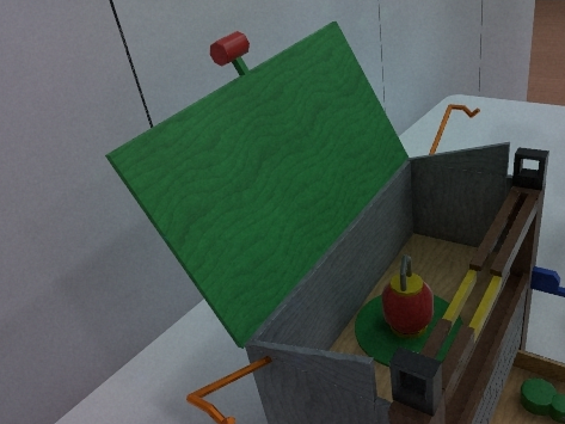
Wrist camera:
What distance is the wooden structure near (281,186) from the camera at?
1: 31 centimeters
2: 137 centimeters
3: 65 centimeters
1
Is the camera closer to the lantern near (409,318) than to the green two-lobed block near (557,405)?
1: Yes
2: No
1
How far away does the spot at (137,87) sit from the point where this was shot?
1: 174 centimeters
2: 337 centimeters
3: 89 centimeters
4: 46 centimeters
4
Could you figure out which of the spot at (497,43) and the spot at (238,161) is farther away?
1: the spot at (238,161)
2: the spot at (497,43)
2
Compute the depth of the spot at (94,410) in camera coordinates.
1: 24 centimeters
2: 68 centimeters
3: 48 centimeters
4: 34 centimeters
3
Distance between the spot at (238,161) and the lantern near (409,318) please
1: 15 centimeters
2: 4 centimeters
3: 8 centimeters
4: 2 centimeters
1
60 centimeters — is the spot at (468,67) closer than that to the camera?
1: No
2: Yes
1
